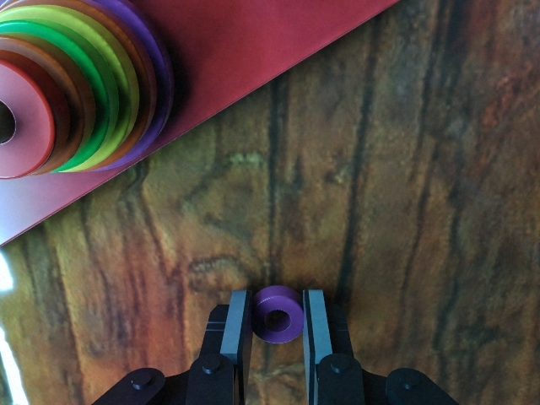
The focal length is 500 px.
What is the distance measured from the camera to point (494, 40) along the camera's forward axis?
152mm

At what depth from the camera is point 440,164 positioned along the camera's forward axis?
0.549ft

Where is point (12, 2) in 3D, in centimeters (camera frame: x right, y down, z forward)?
(-6.2, -4.8, 12.3)

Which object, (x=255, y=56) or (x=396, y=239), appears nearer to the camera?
(x=255, y=56)

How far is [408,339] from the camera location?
0.20 m

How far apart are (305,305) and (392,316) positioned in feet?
0.14

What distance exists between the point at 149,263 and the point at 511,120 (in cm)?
13.5

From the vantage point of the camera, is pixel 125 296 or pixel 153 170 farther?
pixel 125 296

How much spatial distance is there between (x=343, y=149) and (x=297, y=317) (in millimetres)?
62

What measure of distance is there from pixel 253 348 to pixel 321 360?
0.208ft

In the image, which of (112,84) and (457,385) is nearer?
(112,84)

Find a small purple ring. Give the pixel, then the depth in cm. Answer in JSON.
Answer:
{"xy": [294, 302], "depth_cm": 17.6}

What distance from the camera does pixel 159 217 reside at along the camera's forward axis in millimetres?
177

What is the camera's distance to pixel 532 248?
0.590 feet

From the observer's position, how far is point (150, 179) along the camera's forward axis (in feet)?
0.56

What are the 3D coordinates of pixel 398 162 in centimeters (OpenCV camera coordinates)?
(4.3, -1.4, 16.7)

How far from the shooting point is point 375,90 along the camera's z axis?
0.16m

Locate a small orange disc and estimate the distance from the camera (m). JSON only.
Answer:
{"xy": [66, 65], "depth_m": 0.105}

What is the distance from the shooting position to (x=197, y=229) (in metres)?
0.18
